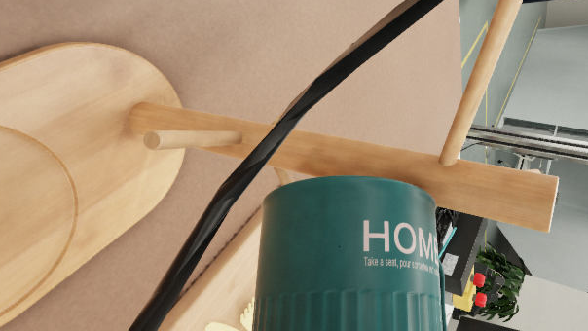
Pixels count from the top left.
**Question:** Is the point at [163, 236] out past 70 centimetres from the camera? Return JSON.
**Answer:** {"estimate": false}

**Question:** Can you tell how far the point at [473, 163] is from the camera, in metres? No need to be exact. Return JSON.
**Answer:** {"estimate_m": 0.18}

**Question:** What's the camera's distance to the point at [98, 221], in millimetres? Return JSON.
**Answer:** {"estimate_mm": 317}

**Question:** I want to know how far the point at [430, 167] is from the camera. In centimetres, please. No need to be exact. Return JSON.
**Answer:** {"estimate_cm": 18}

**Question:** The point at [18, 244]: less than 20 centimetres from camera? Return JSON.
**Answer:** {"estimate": false}

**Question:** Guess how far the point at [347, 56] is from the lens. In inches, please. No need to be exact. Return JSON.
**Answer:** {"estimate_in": 3}

